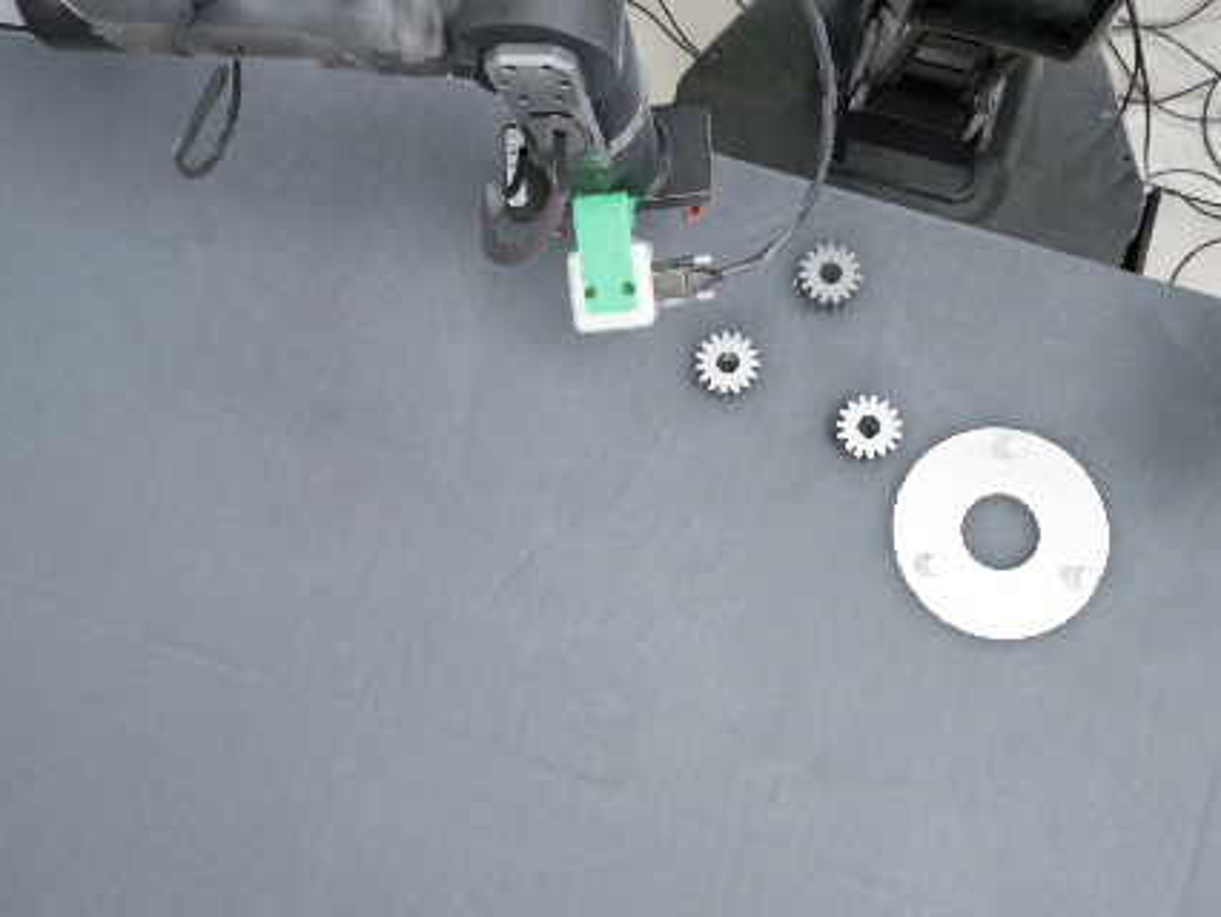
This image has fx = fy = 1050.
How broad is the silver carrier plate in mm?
about 139 mm
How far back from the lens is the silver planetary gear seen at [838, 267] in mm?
about 703 mm
